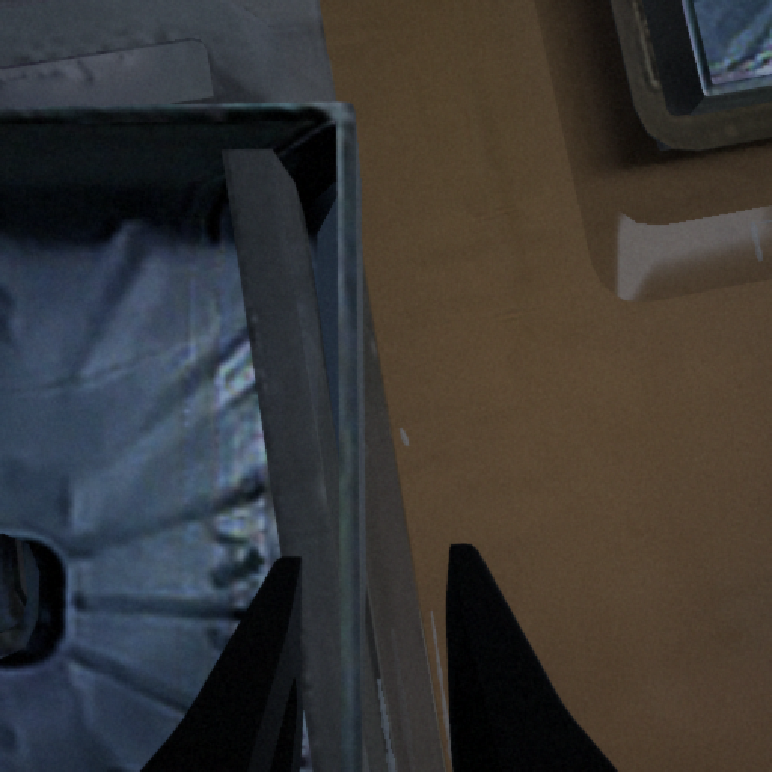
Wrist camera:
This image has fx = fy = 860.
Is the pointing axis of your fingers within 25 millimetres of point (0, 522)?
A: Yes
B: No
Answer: B: No
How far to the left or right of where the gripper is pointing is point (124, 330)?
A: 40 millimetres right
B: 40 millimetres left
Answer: B: 40 millimetres left
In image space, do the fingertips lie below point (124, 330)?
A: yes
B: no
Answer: A: yes
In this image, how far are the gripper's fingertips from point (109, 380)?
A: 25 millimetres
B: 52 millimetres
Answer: B: 52 millimetres
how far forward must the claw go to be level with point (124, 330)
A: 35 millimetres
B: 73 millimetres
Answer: A: 35 millimetres
